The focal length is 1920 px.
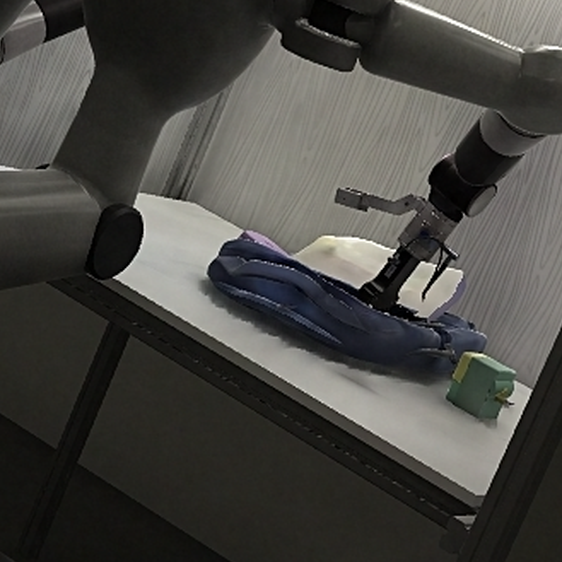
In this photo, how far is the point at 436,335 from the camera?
2.767m

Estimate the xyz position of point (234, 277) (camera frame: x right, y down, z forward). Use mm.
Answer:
(-66, -5, 2761)

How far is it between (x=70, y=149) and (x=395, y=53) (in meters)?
0.444

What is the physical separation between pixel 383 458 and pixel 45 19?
93.1 centimetres

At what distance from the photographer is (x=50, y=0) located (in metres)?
2.773

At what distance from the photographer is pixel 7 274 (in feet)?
7.646

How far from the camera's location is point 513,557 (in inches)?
85.75

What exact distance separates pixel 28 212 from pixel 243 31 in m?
0.350

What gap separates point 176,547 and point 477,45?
1887 millimetres

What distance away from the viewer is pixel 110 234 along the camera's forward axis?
2.459 metres

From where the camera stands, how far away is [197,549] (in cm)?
403.2

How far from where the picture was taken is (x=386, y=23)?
2.328m

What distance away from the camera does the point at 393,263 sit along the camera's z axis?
2760mm

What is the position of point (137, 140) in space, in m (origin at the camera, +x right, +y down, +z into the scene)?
(-0.184, -0.180, 2.459)

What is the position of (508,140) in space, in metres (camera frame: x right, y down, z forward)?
(0.298, -0.184, 2.505)

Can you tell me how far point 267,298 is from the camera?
2.735 meters

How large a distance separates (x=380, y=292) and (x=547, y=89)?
0.497m
